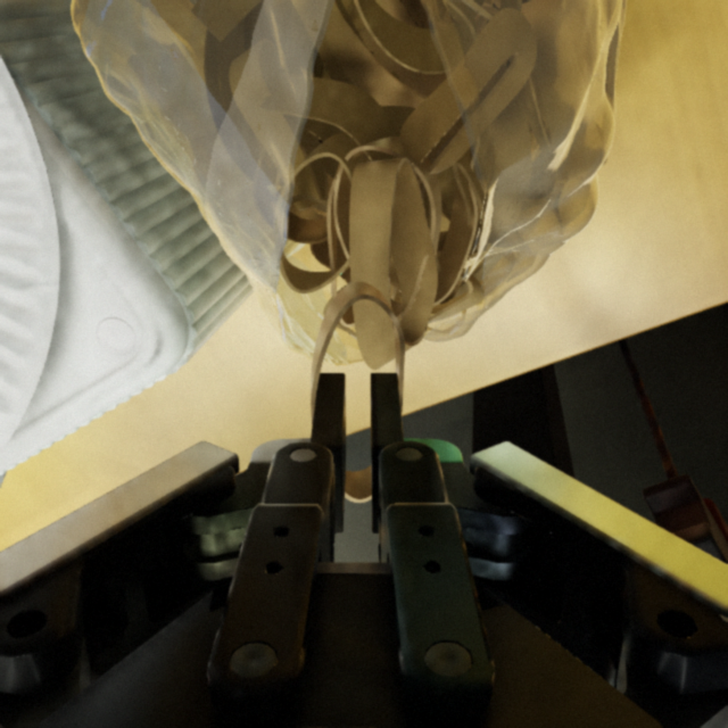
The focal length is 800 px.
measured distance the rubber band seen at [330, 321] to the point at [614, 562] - 3.4 in
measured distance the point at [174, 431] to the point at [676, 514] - 10.5 in
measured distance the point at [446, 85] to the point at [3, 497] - 15.9 in
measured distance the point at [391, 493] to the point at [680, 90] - 10.8 in
